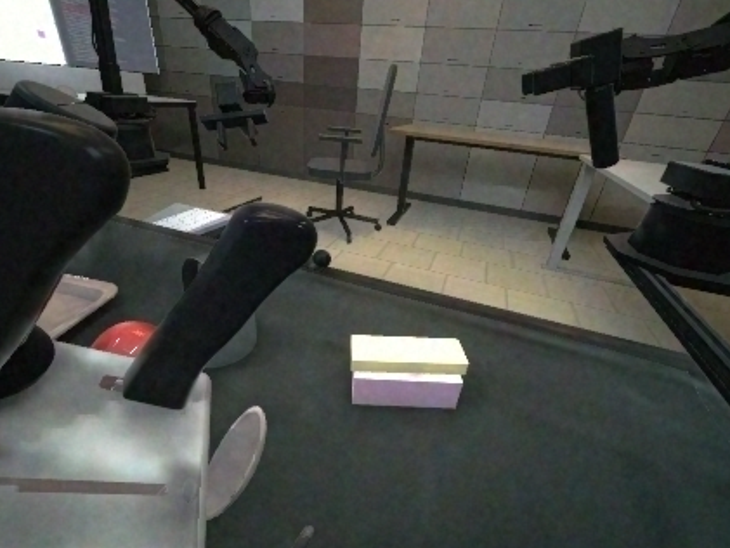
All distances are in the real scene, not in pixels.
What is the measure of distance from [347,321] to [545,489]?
0.18 m

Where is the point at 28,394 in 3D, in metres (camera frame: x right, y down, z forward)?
(-0.066, 0.024, 0.065)

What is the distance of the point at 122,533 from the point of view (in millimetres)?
57

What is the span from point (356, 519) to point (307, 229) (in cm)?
15.5

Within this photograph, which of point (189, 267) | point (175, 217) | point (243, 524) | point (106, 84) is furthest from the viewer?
point (175, 217)

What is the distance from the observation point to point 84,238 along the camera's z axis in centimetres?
4.5

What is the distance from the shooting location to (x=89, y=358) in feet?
0.26

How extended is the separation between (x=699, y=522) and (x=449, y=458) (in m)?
0.13

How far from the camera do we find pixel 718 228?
0.38 m

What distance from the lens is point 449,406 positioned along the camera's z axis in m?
0.22

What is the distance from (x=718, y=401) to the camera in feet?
0.83

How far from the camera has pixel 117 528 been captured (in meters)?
0.06

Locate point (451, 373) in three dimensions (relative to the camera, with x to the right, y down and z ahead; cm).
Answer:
(5.5, 6.4, 21.6)

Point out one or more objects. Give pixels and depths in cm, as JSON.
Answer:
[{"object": "black-handled knife", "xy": [226, 290], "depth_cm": 7.1}, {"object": "two-tone rectangular block", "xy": [430, 363], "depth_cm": 21.1}, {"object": "toy fork", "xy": [302, 543], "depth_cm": 6.7}, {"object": "toy spoon", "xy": [233, 472], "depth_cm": 10.4}]

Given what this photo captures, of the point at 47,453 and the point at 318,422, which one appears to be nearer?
the point at 47,453

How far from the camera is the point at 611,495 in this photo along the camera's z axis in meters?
0.18

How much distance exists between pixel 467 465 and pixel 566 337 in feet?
0.59

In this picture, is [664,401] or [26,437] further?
[664,401]
